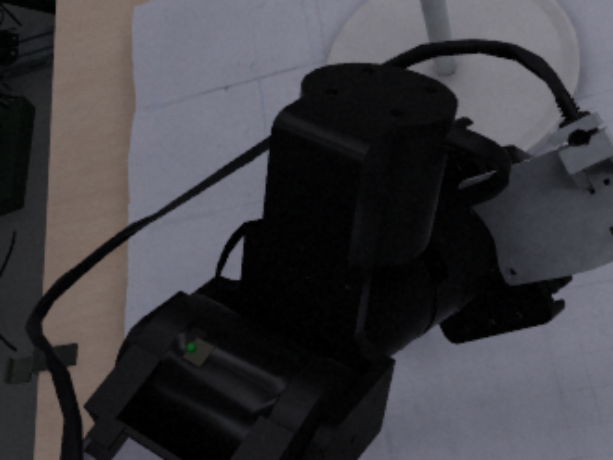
### From the camera, how far is the surface at (424, 95)? A rough figure will do. Write numbers in words.
Twenty-nine centimetres

### I need to know if the surface at (292, 195) is closer than 15 centimetres to the camera. Yes or no?
No

### Depth of the surface at (244, 290) from the viewer? A rough figure will do. Write numbers in words.
Thirty-one centimetres

### Tell me the distance between the camera and the surface at (19, 89). A rough figure will do. Write numbers in words.
One hundred seventy centimetres

### Figure out whether the surface at (541, 25) or the surface at (305, 377) is nearer the camera.
The surface at (305, 377)

### Are the camera and the surface at (307, 130) separated by more than 20 centimetres? Yes or no?
Yes

